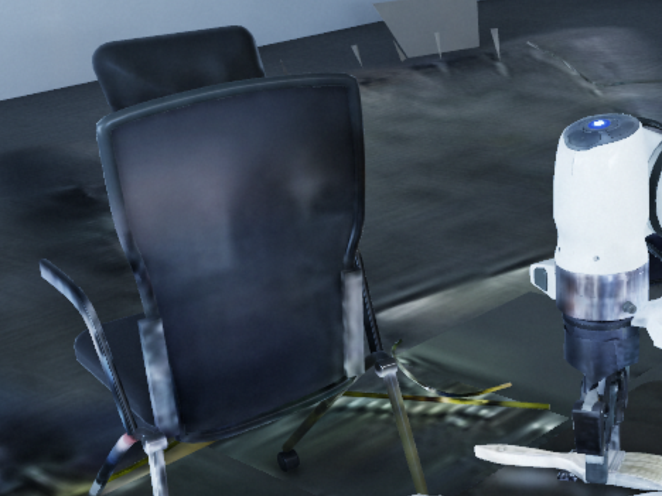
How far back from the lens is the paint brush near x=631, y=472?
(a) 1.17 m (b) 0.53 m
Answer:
(a)
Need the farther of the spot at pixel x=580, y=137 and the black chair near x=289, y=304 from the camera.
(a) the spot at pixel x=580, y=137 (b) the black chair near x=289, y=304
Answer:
(b)
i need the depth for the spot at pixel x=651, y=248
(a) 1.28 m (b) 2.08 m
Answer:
(a)
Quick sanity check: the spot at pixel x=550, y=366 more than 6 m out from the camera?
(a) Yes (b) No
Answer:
(b)
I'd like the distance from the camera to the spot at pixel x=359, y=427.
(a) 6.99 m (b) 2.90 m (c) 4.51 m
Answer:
(b)
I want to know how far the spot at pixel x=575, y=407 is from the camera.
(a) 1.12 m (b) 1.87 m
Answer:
(a)
